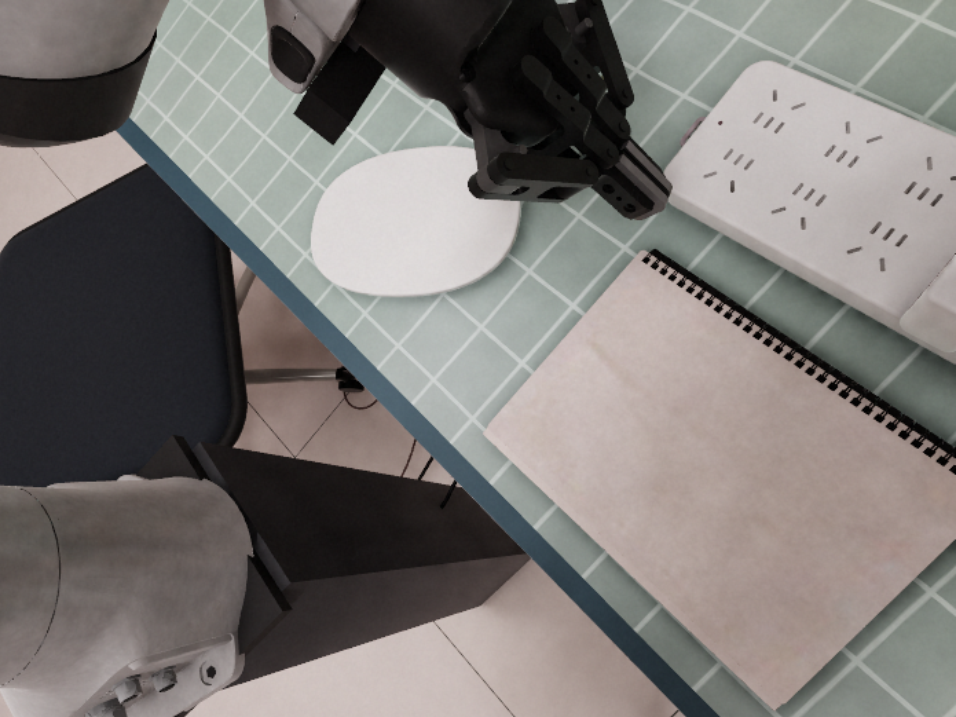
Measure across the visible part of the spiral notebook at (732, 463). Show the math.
Real size ≈ 15.2 cm
Opposite edges: (628, 573), (828, 363)
Size in the image = √((828 − 628)² + (573 − 363)²) = 290 px
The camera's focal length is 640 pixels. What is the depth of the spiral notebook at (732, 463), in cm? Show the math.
Depth = focal length × real size / size in the image = 640 × 15.2 / 290 = 33.5 cm
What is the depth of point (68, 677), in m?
0.375
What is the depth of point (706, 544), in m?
0.340
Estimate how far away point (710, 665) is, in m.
0.338
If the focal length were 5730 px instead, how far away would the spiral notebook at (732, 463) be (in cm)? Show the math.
Depth = focal length × real size / size in the image = 5730 × 15.2 / 290 = 300.3 cm
